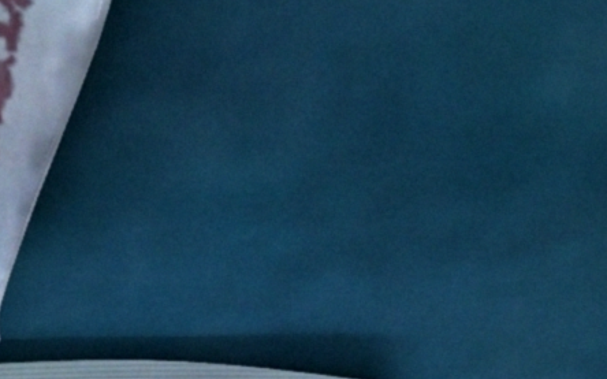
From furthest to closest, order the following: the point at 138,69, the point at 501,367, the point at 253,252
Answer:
the point at 501,367 > the point at 253,252 > the point at 138,69

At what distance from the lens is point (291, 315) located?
179mm

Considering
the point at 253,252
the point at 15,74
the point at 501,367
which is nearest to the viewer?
the point at 15,74

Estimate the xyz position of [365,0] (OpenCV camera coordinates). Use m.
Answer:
(0.009, -0.028, 0.138)

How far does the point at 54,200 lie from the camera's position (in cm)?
15.8

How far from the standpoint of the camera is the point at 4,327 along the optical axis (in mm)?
177

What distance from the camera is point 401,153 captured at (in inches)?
6.15

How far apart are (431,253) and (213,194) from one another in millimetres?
42

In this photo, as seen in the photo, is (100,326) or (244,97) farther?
(100,326)

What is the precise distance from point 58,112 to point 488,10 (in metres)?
0.07

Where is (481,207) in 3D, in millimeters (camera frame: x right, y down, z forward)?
(32, 3, 165)

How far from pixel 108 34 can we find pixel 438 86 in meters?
0.05

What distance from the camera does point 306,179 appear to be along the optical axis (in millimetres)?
159

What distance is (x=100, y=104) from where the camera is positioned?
0.15 m

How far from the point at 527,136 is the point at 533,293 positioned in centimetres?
3.8

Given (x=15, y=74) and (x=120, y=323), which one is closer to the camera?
(x=15, y=74)

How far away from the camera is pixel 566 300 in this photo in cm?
18.0

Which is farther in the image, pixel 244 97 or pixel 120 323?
pixel 120 323

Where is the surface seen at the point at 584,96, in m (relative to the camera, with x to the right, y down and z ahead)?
(0.045, -0.015, 0.151)

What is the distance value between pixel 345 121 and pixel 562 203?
4.3 centimetres

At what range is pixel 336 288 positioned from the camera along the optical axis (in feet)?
0.57

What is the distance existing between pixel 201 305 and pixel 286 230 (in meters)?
0.03

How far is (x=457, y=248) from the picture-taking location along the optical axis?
0.17 metres
